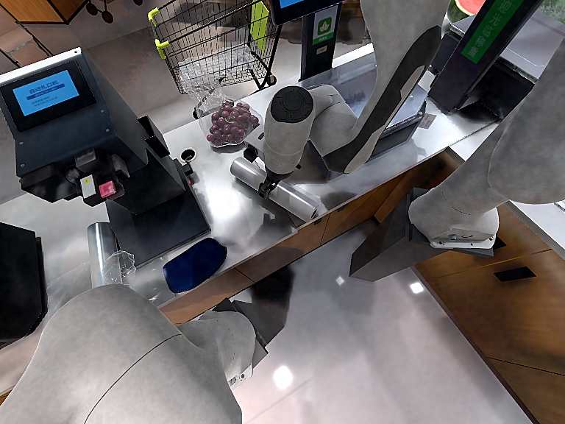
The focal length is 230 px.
Could you tell me the width of the dark blue cloth?
Answer: 10.4cm
Depth-wise, which is further back, the clear bag roll at <287, 188> or the black boxy machine at <87, 149>?
Answer: the clear bag roll
Give me the range from the camera to the dark blue cloth.
Answer: 63.7cm
